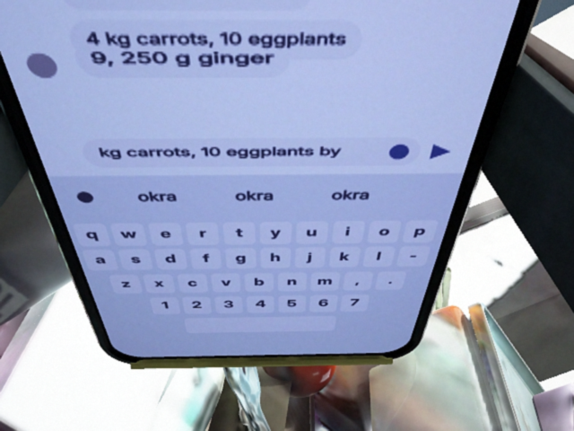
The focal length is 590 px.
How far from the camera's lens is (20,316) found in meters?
0.38

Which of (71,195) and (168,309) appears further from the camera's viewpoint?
(168,309)

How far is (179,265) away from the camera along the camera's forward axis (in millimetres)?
114

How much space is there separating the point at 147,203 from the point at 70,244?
1.9cm

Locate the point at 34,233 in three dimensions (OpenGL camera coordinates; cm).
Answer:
(-12.8, -0.9, -30.2)

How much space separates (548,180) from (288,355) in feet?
0.27

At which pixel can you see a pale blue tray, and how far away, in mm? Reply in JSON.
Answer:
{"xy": [502, 358], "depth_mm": 463}

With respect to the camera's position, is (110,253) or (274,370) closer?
(110,253)

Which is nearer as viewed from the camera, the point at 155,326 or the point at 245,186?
the point at 245,186

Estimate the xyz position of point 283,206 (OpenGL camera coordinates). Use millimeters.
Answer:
(-1, 2, -103)

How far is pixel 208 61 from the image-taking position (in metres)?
0.08

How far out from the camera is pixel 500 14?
78mm

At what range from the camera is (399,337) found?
0.14 metres

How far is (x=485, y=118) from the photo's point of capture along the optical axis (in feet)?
0.30

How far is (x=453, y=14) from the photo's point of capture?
7.7 centimetres

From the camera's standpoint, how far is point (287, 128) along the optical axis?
0.297ft

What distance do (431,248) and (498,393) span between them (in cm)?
31.3

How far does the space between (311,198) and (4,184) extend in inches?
1.89
